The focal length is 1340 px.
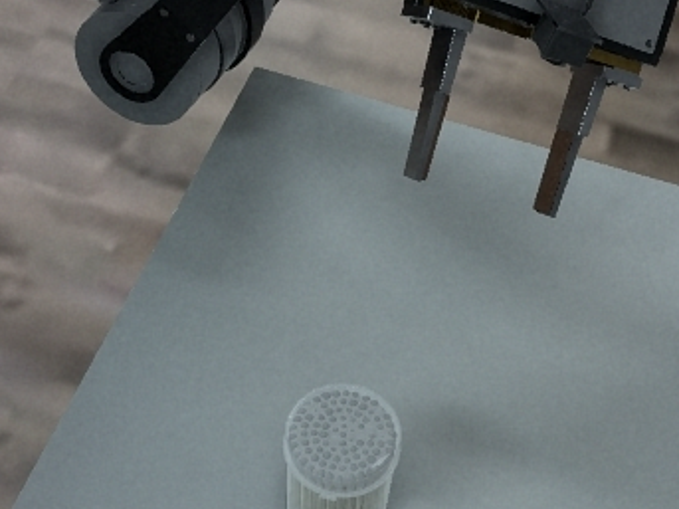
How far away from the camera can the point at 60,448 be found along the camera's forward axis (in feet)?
2.374

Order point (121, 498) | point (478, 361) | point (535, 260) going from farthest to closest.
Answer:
point (535, 260) > point (478, 361) > point (121, 498)

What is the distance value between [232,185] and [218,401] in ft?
0.524

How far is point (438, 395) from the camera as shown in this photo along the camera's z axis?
2.480 ft

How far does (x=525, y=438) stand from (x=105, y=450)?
0.228 metres

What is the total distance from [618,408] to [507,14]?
23.5cm

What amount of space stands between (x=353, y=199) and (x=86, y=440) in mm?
230

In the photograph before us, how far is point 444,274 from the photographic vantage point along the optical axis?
0.811 meters

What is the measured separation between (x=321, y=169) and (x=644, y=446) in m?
0.272

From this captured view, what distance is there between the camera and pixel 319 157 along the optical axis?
866 millimetres

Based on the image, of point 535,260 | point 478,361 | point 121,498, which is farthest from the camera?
point 535,260

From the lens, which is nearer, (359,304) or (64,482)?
(64,482)

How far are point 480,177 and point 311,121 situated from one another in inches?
4.60

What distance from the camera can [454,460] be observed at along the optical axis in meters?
0.730

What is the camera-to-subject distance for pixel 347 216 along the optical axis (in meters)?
0.836

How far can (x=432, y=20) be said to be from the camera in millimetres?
678

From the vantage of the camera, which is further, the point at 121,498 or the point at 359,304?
the point at 359,304

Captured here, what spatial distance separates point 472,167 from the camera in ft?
2.849

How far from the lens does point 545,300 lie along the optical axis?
0.803 m

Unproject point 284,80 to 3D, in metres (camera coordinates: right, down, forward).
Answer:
(-0.037, -0.117, 0.909)

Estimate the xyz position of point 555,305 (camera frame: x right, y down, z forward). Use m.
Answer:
(0.130, 0.031, 0.800)

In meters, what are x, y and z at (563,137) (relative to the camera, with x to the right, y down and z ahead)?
(0.123, -0.064, 0.730)

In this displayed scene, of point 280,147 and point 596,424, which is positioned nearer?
point 596,424
